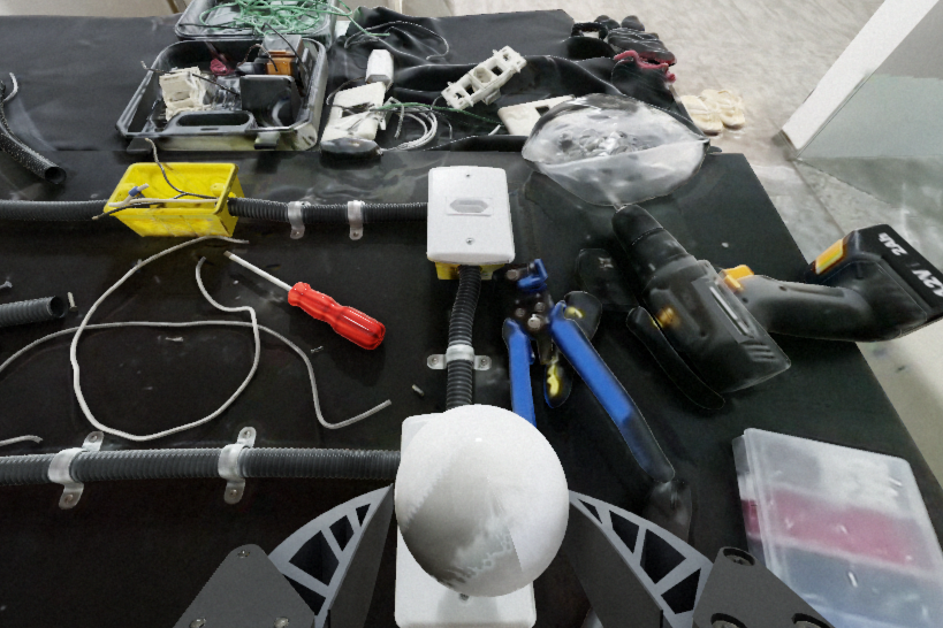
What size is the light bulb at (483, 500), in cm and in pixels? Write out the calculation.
True size ≈ 5.4 cm
Edge pixels: (394, 500), (568, 500)
Size in pixels = 568 - 394 = 174 px
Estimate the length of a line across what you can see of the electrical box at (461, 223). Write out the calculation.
True size ≈ 7.5 cm
Edge pixels: (427, 223), (511, 223)
Size in pixels = 511 - 427 = 84 px
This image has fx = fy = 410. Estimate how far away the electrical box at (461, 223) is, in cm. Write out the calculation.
Distance from the camera = focal length × true size / size in pixels = 410 × 7.5 / 84 = 36.6 cm
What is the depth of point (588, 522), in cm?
12.0
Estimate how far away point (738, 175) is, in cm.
47.0
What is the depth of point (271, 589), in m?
0.083
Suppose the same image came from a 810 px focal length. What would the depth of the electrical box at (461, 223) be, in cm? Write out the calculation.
Distance from the camera = focal length × true size / size in pixels = 810 × 7.5 / 84 = 72.3 cm
